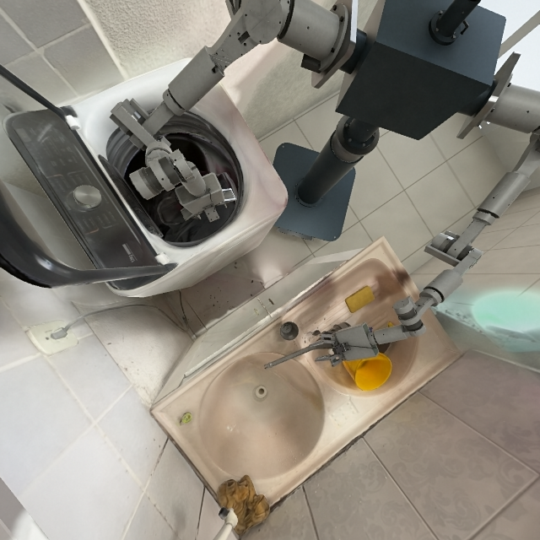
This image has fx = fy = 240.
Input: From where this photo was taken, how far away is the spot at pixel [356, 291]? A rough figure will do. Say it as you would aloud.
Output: Ninety-six centimetres
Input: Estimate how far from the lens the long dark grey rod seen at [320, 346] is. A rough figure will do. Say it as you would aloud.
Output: Ninety centimetres
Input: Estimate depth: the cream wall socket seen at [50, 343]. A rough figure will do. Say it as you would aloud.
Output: Sixty-one centimetres
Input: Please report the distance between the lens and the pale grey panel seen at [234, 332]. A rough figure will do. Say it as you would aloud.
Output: One hundred centimetres
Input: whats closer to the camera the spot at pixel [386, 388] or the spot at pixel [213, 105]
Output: The spot at pixel [213, 105]
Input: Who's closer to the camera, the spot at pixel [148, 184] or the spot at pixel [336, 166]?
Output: The spot at pixel [148, 184]
